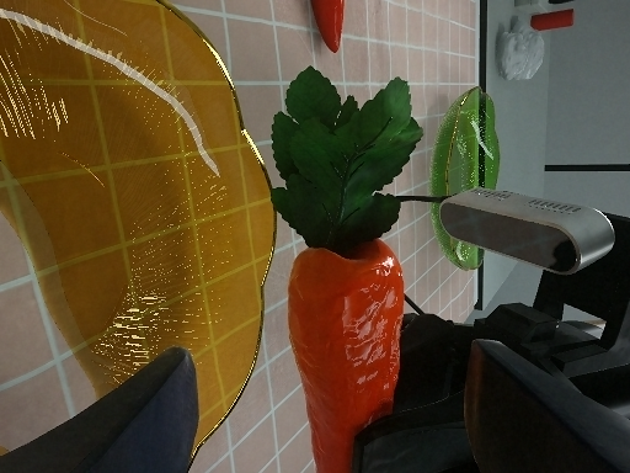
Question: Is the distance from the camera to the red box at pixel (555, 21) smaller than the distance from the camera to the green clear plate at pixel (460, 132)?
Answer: no

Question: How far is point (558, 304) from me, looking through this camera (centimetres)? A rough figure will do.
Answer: around 24 centimetres

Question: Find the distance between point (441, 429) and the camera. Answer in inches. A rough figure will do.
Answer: around 6 inches

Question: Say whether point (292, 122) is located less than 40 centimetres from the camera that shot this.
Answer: yes

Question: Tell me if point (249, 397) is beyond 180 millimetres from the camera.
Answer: yes

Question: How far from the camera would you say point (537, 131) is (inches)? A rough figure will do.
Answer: around 50 inches

